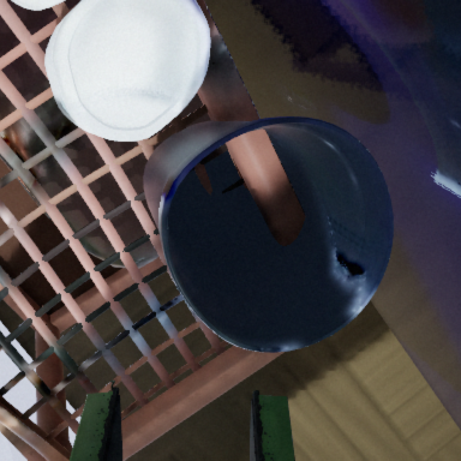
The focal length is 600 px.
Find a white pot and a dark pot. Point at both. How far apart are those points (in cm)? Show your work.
White pot: at (161, 45), depth ≈ 23.1 cm
Dark pot: at (222, 283), depth ≈ 28.2 cm
Difference across the image ≈ 10.0 cm
Depth difference = 28.2 − 23.1 = 5.1 cm
Straight-line distance = √(difference across the image² + depth difference²) = √(10.0² + 5.1²) = 11.2 cm
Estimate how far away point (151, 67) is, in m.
0.233
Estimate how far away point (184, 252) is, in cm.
29.1
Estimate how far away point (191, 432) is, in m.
0.742
